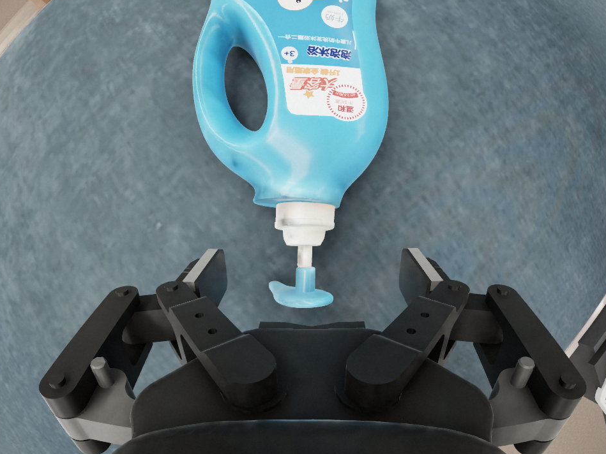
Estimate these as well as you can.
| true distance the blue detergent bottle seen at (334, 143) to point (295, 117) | 26 mm |
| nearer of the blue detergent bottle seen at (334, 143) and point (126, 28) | the blue detergent bottle seen at (334, 143) |
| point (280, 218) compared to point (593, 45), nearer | point (280, 218) |
